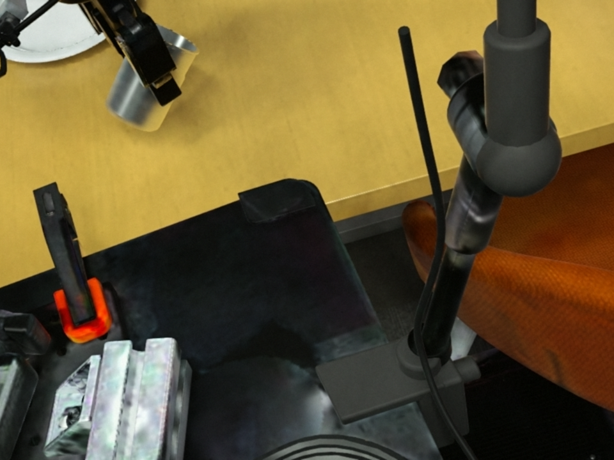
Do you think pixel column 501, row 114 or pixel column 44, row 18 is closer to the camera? pixel column 501, row 114
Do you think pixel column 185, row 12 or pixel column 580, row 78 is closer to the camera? pixel column 580, row 78
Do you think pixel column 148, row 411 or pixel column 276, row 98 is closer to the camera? pixel column 148, row 411
